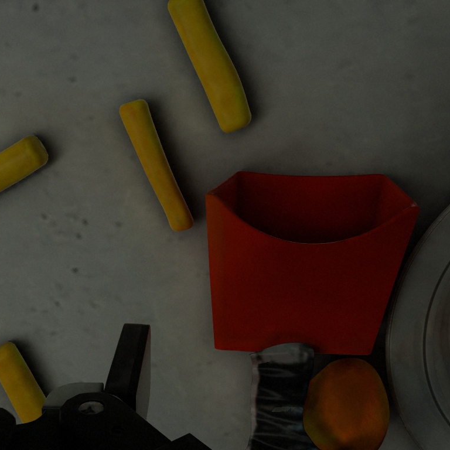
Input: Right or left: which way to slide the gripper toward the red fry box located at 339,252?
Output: right
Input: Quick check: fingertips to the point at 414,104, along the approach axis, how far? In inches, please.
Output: 3.1 in
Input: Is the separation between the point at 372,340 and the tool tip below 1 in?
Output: no
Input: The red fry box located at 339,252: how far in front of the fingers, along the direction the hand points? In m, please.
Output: 0.043 m
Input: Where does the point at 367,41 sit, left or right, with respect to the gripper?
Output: right
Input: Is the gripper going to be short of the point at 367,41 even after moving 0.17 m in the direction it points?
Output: no
